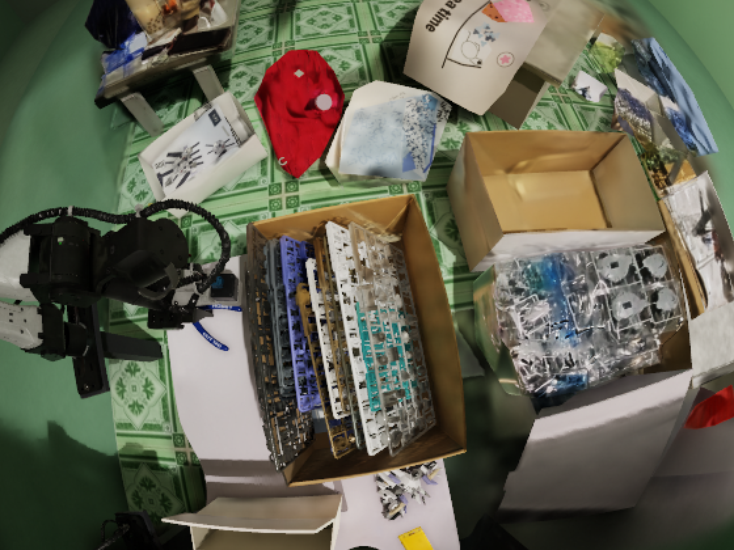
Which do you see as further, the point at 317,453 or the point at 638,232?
the point at 638,232

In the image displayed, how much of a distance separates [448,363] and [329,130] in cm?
74.3

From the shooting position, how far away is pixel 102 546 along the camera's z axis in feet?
1.007

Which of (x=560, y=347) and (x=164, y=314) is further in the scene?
(x=560, y=347)

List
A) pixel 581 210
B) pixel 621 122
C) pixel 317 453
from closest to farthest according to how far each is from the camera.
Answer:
pixel 317 453 → pixel 581 210 → pixel 621 122

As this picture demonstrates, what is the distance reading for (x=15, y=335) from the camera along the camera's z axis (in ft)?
1.037

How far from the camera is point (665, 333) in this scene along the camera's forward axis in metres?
0.593

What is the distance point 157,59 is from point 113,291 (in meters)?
0.772

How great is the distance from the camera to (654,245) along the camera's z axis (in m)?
0.616

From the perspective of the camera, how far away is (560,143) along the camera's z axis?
0.697 metres

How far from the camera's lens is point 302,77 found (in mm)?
951

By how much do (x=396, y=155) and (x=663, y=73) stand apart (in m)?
1.216

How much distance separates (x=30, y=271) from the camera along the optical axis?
0.221 metres

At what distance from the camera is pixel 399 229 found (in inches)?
19.92

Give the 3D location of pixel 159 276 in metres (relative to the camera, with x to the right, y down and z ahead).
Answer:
(-0.212, 0.001, 0.315)

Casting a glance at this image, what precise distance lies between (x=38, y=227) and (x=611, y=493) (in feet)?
3.817

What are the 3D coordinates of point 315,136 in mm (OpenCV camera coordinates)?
(-139, -373, 887)
